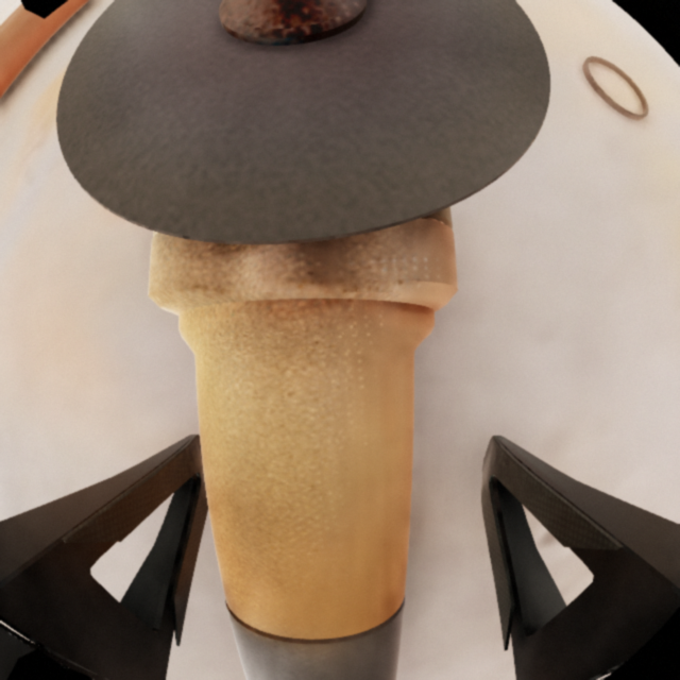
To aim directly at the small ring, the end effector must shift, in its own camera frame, up.
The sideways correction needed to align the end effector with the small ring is 173 millimeters to the right.
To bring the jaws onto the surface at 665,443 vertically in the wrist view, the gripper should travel 30 millimeters down.
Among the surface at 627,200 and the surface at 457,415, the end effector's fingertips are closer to the surface at 457,415.
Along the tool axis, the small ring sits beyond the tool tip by 124 millimeters.
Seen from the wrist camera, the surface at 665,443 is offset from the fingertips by 174 millimeters to the right.
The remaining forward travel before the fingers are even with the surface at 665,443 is 19 millimeters.
